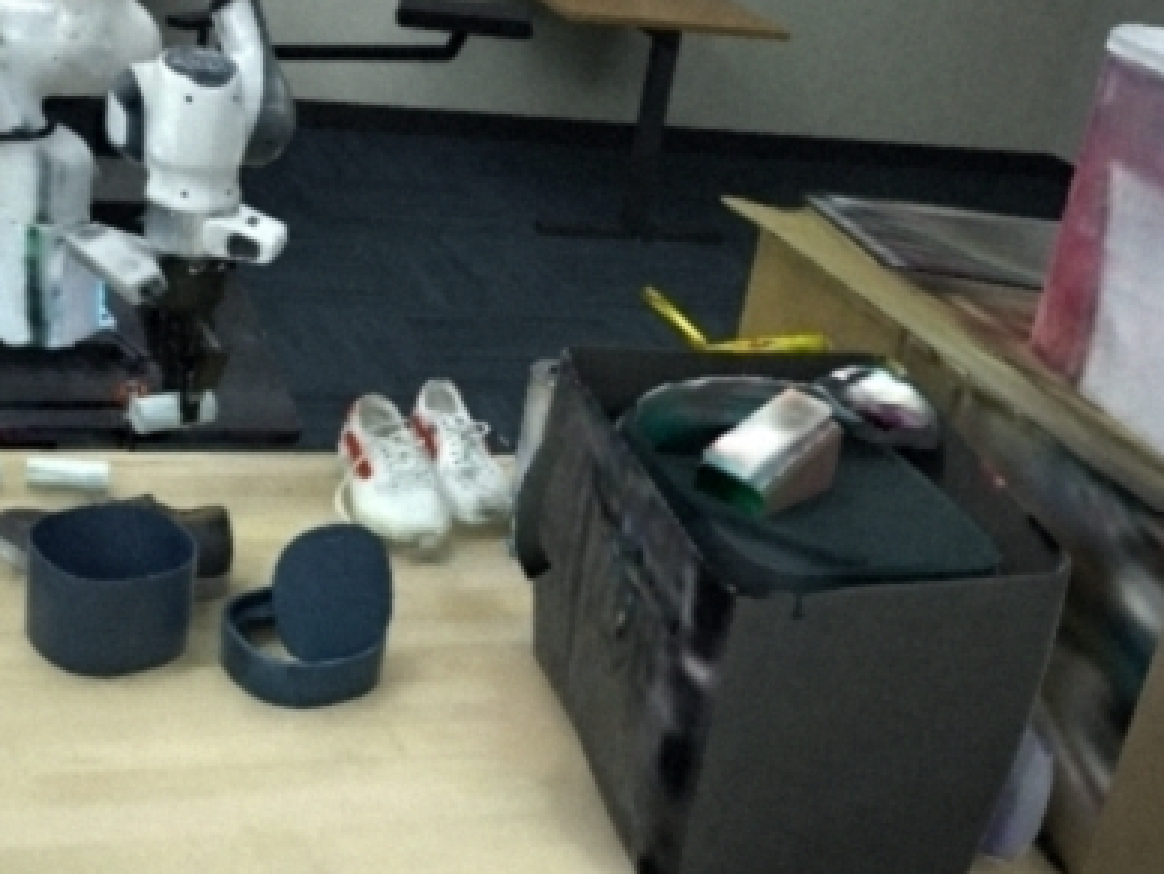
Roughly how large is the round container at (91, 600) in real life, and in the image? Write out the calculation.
Physical size ≈ 13.7 cm
Edges: (27, 591), (194, 591)
Size in pixels = 194 - 27 = 167 px
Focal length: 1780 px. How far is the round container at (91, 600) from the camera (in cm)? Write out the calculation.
Depth = focal length * physical size / size in pixels = 1780 * 13.7 / 167 = 146.0 cm
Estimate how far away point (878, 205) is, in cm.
196.5
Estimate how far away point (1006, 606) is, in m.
1.298
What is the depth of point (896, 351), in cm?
166.7
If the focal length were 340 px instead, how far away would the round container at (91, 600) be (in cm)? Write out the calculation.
Depth = focal length * physical size / size in pixels = 340 * 13.7 / 167 = 27.9 cm
